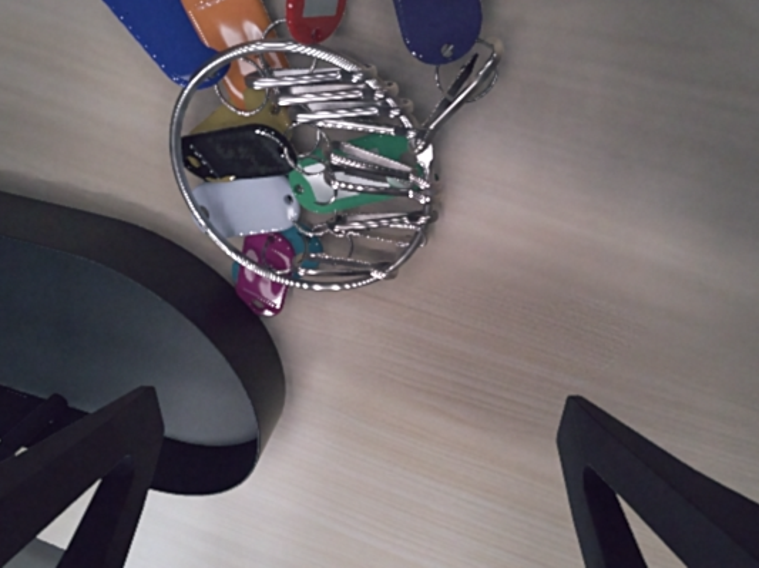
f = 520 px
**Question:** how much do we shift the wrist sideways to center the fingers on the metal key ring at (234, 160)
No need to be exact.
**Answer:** About 2in to the left, I think.

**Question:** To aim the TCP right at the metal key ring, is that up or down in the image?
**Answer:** In the picture, up.

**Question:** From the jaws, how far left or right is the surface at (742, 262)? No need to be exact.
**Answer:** Best guess: 4in to the right.

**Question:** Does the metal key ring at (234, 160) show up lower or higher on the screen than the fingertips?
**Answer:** In the picture, the metal key ring at (234, 160) appears higher than the fingertips.

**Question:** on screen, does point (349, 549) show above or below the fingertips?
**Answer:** In the camera image, point (349, 549) is below the fingertips.

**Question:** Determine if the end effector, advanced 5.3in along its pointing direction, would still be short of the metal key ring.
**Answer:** No

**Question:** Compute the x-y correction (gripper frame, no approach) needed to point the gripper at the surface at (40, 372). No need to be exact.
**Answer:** It's 8in to the left and 4in down.

